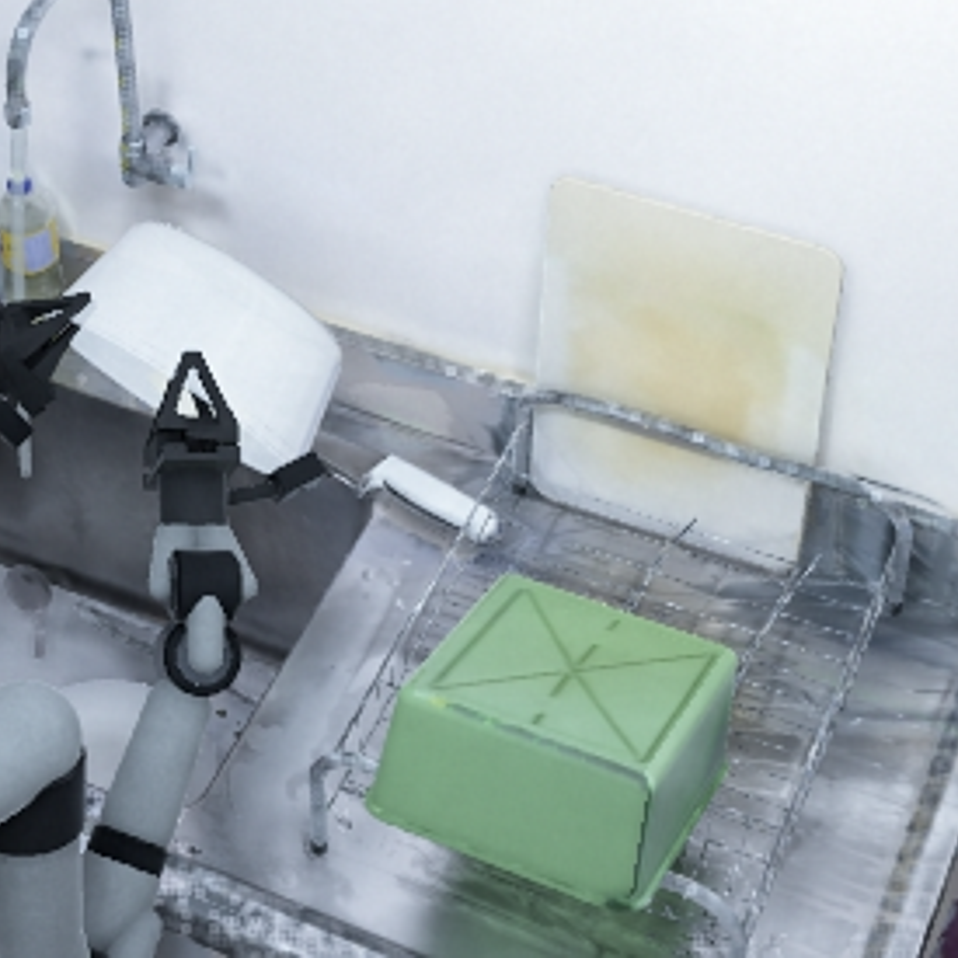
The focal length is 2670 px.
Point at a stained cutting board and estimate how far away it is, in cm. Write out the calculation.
Pixel: (754, 343)
Endpoints: (544, 280), (828, 359)
Size in pixels = √((828 - 544)² + (359 - 280)²) = 295 px
True size ≈ 25.4 cm
Distance = focal length · true size / size in pixels = 2670 · 25.4 / 295 = 229.9 cm
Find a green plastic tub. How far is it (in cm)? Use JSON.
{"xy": [517, 750], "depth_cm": 197.3}
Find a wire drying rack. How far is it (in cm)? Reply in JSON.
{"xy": [346, 761], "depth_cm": 211.8}
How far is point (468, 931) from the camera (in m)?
2.151
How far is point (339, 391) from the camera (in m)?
2.592
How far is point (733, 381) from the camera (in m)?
2.319
